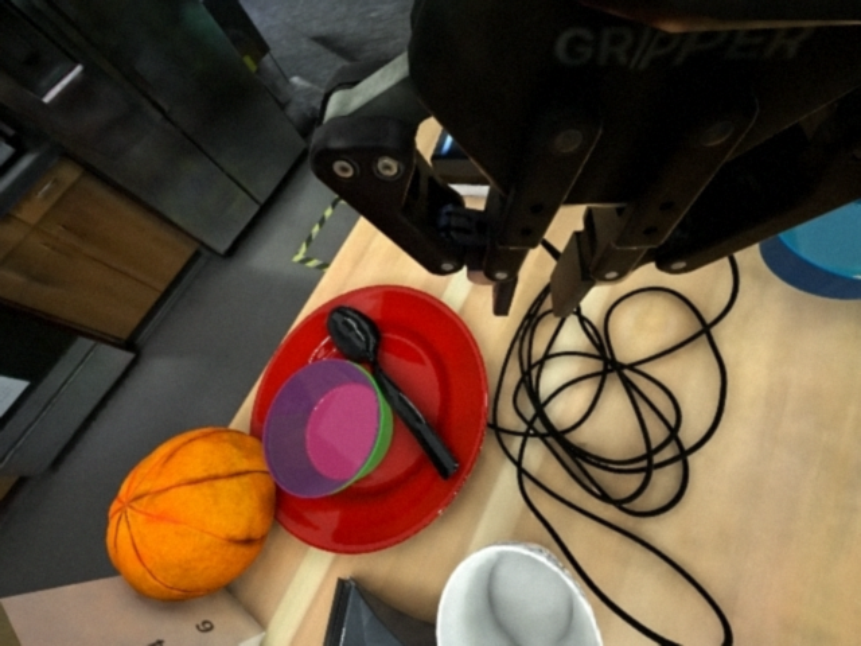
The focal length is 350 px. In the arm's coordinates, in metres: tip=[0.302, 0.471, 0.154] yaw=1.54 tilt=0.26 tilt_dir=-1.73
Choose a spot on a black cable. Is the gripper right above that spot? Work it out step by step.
Black cable: pixel (561, 439)
Going straight down, the gripper lands at: (545, 388)
Offset right in the picture ~ 0.009 m
Offset up in the picture ~ -0.046 m
Picture right, in the arm's axes = (cos(yaw), sin(yaw)) = (cos(1.54), sin(1.54)) = (0.031, 1.000)
Picture up, in the arm's axes = (-sin(yaw), cos(yaw)) = (-1.000, 0.031)
Move = offset right * picture right + offset up * picture up = 0.009 * (0.031, 1.000) + (-0.046) * (-1.000, 0.031) = (0.046, 0.008) m
Goal = tip + move = (0.302, 0.471) + (0.046, 0.008) = (0.348, 0.479) m
Distance to move = sqrt(0.046**2 + 0.008**2) = 0.047 m
Lined up (within 0.02 m)? 0.047 >= 0.02, so no
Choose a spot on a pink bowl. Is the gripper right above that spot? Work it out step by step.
Pink bowl: pixel (318, 440)
Going straight down, the gripper lands at: (545, 388)
Offset right in the picture ~ -0.224 m
Offset up in the picture ~ -0.048 m
Picture right, in the arm's axes = (cos(yaw), sin(yaw)) = (cos(1.54), sin(1.54)) = (0.031, 1.000)
Picture up, in the arm's axes = (-sin(yaw), cos(yaw)) = (-1.000, 0.031)
Move = offset right * picture right + offset up * picture up = -0.224 * (0.031, 1.000) + (-0.048) * (-1.000, 0.031) = (0.041, -0.225) m
Goal = tip + move = (0.302, 0.471) + (0.041, -0.225) = (0.343, 0.246) m
Distance to move = sqrt(0.041**2 + (-0.225)**2) = 0.229 m
Lined up (within 0.02 m)? 0.229 >= 0.02, so no
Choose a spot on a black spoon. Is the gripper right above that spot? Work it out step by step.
Black spoon: pixel (342, 326)
Going straight down, the gripper lands at: (545, 388)
Offset right in the picture ~ -0.205 m
Offset up in the picture ~ 0.070 m
Picture right, in the arm's axes = (cos(yaw), sin(yaw)) = (cos(1.54), sin(1.54)) = (0.031, 1.000)
Picture up, in the arm's axes = (-sin(yaw), cos(yaw)) = (-1.000, 0.031)
Move = offset right * picture right + offset up * picture up = -0.205 * (0.031, 1.000) + 0.070 * (-1.000, 0.031) = (-0.076, -0.203) m
Goal = tip + move = (0.302, 0.471) + (-0.076, -0.203) = (0.226, 0.268) m
Distance to move = sqrt((-0.076)**2 + (-0.203)**2) = 0.217 m
Lined up (within 0.02 m)? 0.217 >= 0.02, so no
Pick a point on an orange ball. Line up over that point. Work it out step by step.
Orange ball: pixel (194, 509)
Going straight down, the gripper lands at: (545, 388)
Offset right in the picture ~ -0.266 m
Offset up in the picture ~ -0.108 m
Picture right, in the arm's axes = (cos(yaw), sin(yaw)) = (cos(1.54), sin(1.54)) = (0.031, 1.000)
Picture up, in the arm's axes = (-sin(yaw), cos(yaw)) = (-1.000, 0.031)
Move = offset right * picture right + offset up * picture up = -0.266 * (0.031, 1.000) + (-0.108) * (-1.000, 0.031) = (0.100, -0.269) m
Goal = tip + move = (0.302, 0.471) + (0.100, -0.269) = (0.402, 0.202) m
Distance to move = sqrt(0.100**2 + (-0.269)**2) = 0.287 m
Lined up before moving (within 0.02 m)? 0.287 >= 0.02, so no
